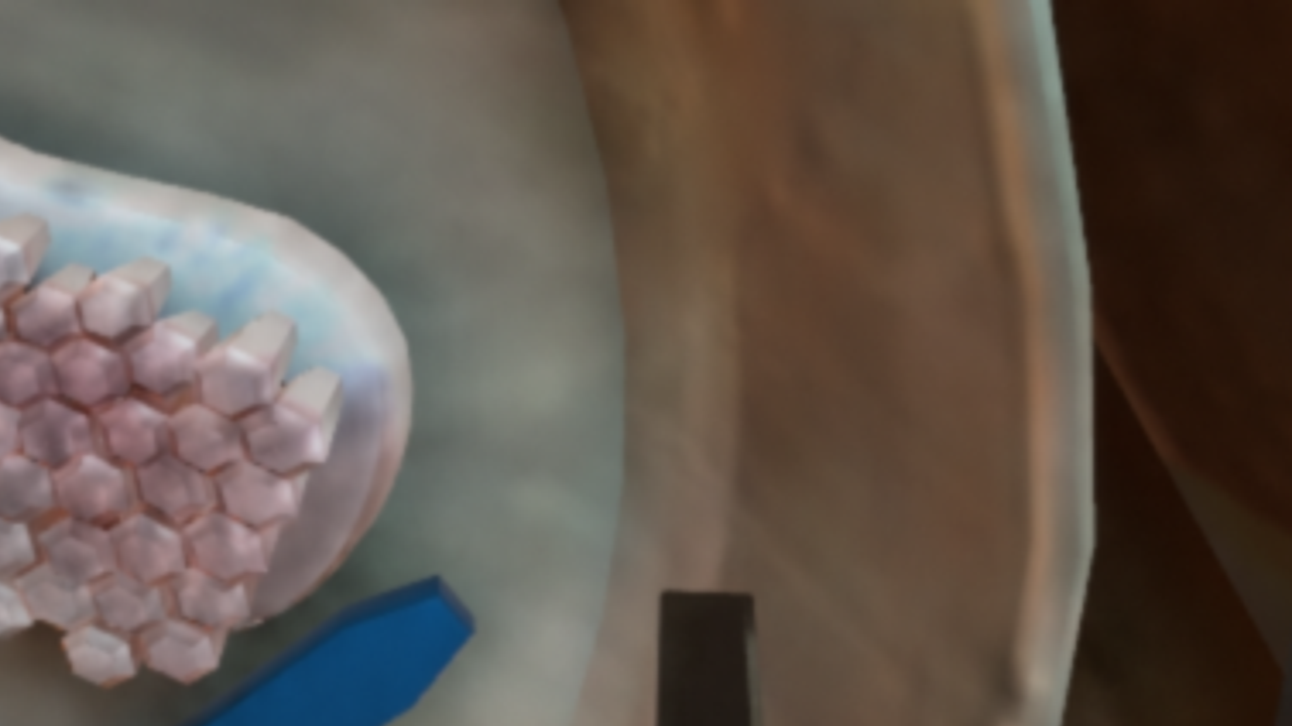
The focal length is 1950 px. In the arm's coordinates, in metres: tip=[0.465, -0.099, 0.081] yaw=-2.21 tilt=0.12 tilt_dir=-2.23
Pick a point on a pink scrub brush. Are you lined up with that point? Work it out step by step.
Pink scrub brush: pixel (66, 378)
Going straight down, the gripper lands at: (917, 547)
Offset right in the picture ≈ -0.091 m
Offset up in the picture ≈ 0.011 m
Picture right, in the arm's axes = (cos(yaw), sin(yaw)) = (cos(-2.21), sin(-2.21)) = (-0.597, -0.803)
Picture up, in the arm's axes = (-sin(yaw), cos(yaw)) = (0.803, -0.597)
Move = offset right · picture right + offset up · picture up = -0.091 · (-0.597, -0.803) + 0.011 · (0.803, -0.597) = (0.063, 0.067) m
Goal = tip + move = (0.465, -0.099) + (0.063, 0.067) = (0.528, -0.032) m
Distance to move = √(0.063² + 0.067²) = 0.092 m
Lined up (within 0.02 m)? 0.092 ≥ 0.02, so no
